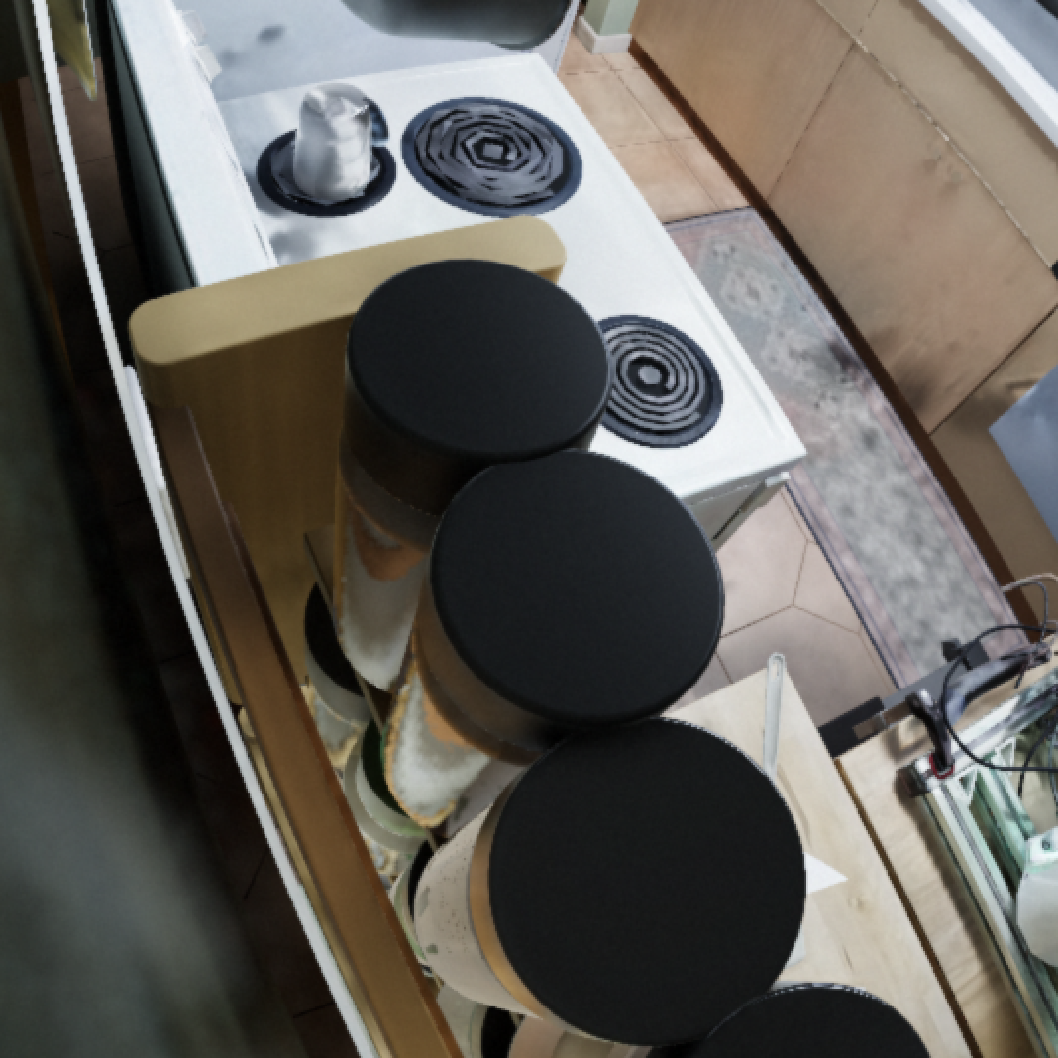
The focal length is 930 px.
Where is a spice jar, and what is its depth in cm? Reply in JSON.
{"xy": [520, 555], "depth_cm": 13.5}
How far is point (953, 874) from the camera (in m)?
0.952
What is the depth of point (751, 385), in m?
1.105
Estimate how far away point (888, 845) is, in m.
0.960
